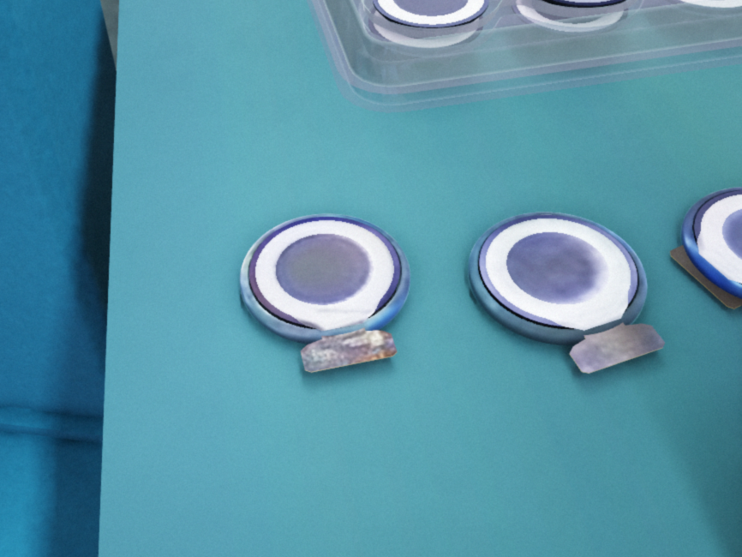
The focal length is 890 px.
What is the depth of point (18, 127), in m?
0.552
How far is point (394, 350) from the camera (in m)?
0.237
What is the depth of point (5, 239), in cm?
62.5
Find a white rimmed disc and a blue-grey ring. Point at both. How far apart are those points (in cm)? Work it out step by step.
White rimmed disc: at (542, 255), depth: about 25.8 cm
Blue-grey ring: at (505, 315), depth: about 24.3 cm
Difference across the image: about 2.1 cm
Depth difference = 25.8 - 24.3 = 1.5 cm
Total distance = sqrt(difference across the image^2 + depth difference^2) = sqrt(2.1^2 + 1.5^2) = 2.6 cm
